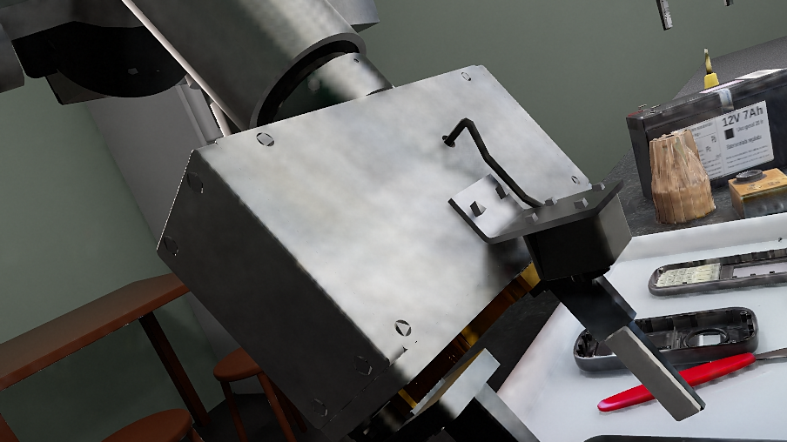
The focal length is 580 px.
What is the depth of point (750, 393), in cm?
28.2
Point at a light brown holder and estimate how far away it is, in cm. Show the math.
Location: (676, 163)
Endpoints: (669, 135), (687, 221)
Apparent size = sqrt((687 - 669)**2 + (221 - 135)**2) = 88 px
Real size ~ 8.3 cm
Distance from the camera = focal length * real size / apparent size = 580 * 8.3 / 88 = 54.7 cm
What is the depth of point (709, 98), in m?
0.585
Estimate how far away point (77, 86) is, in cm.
50.7
